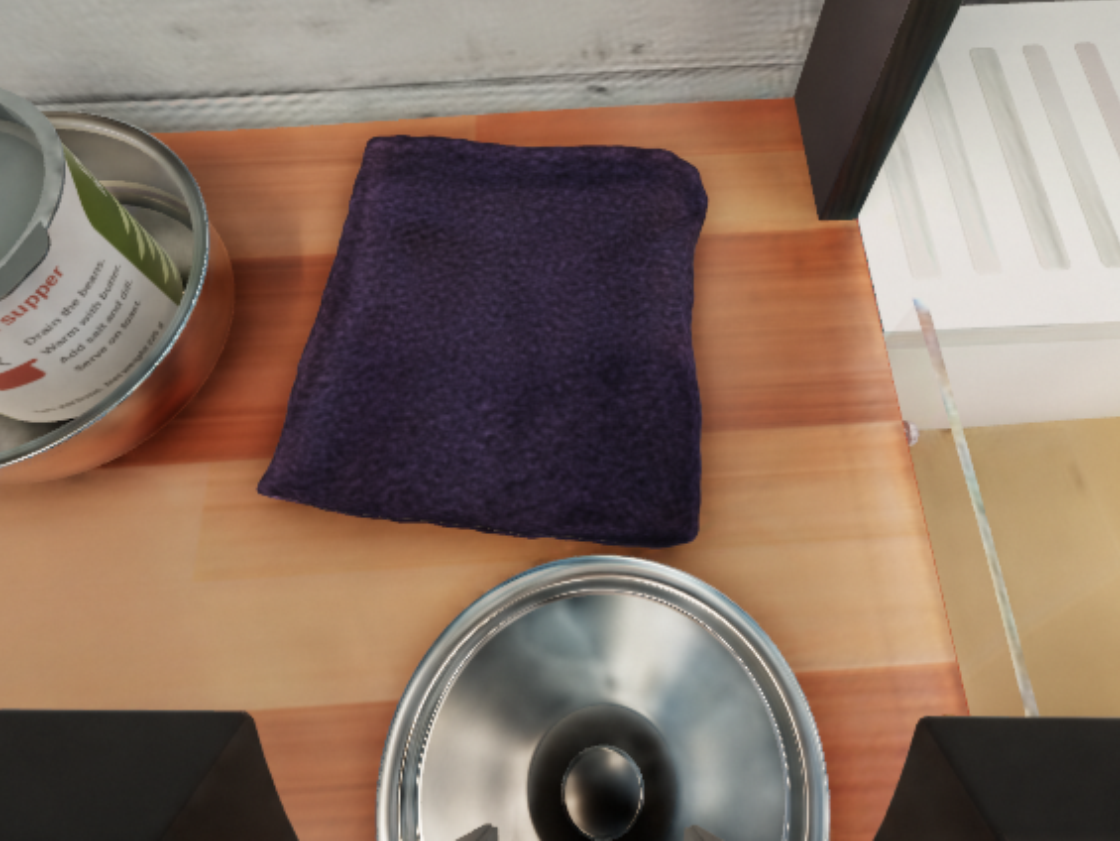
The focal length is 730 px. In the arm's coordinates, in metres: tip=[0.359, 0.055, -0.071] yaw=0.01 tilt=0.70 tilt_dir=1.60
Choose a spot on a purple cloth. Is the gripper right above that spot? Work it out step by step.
Purple cloth: at (542, 407)
Spot straight below the gripper: (592, 833)
Gap right in the image ≈ -0.014 m
Gap up in the image ≈ 0.091 m
Image right, in the arm's axes = (cos(yaw), sin(yaw)) = (cos(0.01), sin(0.01)) = (1.000, 0.010)
Image up, in the arm's axes = (-sin(yaw), cos(yaw)) = (-0.010, 1.000)
Move = gap right * image right + gap up * image up = -0.014 * (1.000, 0.010) + 0.091 * (-0.010, 1.000) = (-0.015, 0.091) m
New position = tip + move = (0.359, 0.055) + (-0.015, 0.091) = (0.344, 0.146) m
Length of the move = sqrt((-0.015)^2 + 0.091^2) = 0.092 m
Lined up (within 0.02 m)? 0.092 >= 0.02, so no
